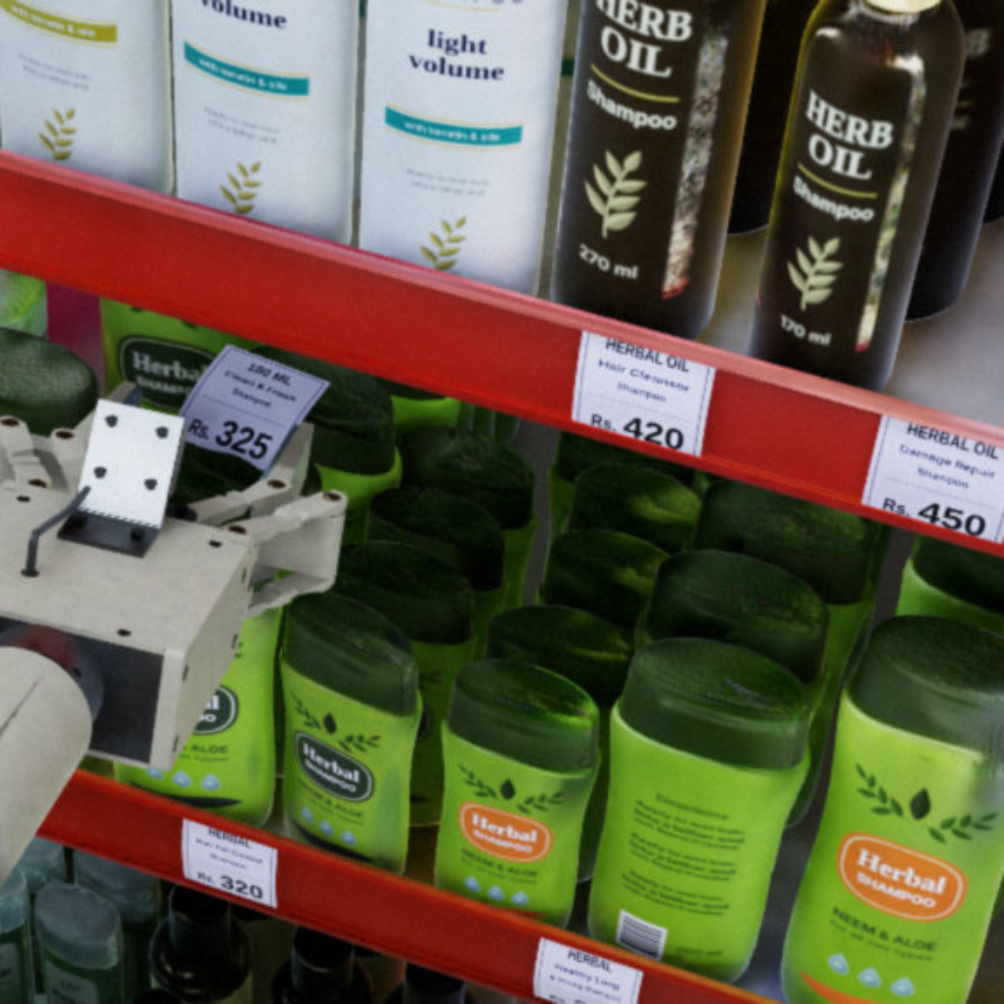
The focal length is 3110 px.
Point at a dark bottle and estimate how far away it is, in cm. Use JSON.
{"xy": [825, 291], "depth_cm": 87.4}
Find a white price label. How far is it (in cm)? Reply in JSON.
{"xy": [250, 391], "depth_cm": 109.8}
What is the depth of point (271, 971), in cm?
143.6
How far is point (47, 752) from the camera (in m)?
0.835
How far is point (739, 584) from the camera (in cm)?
105.1
